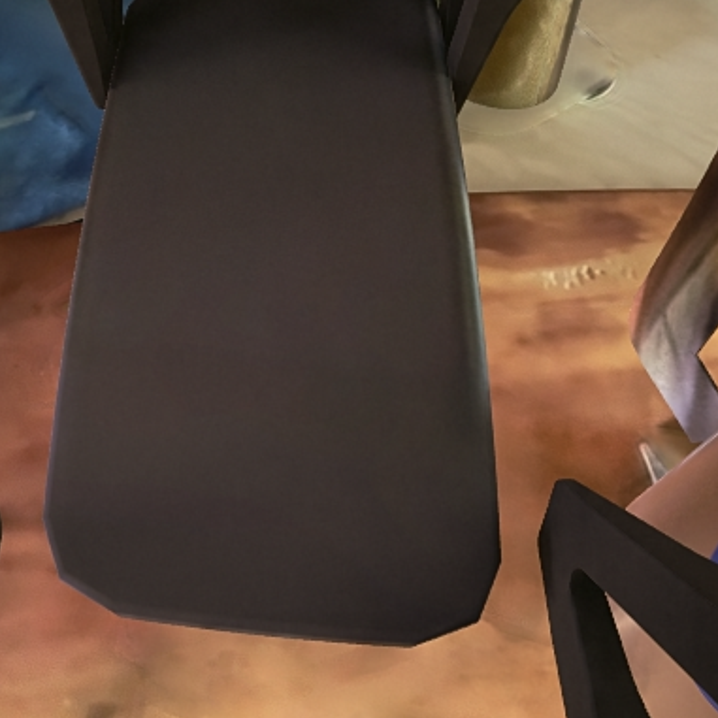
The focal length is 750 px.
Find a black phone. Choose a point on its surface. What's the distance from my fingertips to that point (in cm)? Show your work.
Where the fingertips would meet: pixel (271, 509), depth ≈ 11.4 cm
Black phone: pixel (351, 464), depth ≈ 12.0 cm
Ahead = object depth - fingertip depth = 12.0 - 11.4 = 0.6 cm
Right of the fingertips ≈ 1.3 cm
Down from the fingertips ≈ -0.6 cm
Straight-line distance = √(ahead² + right² + down²) = √(0.6² + 1.3² + (-0.6)²) = 1.6 cm
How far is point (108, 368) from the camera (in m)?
0.129
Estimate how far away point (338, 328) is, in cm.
12.9
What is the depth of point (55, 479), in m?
0.122
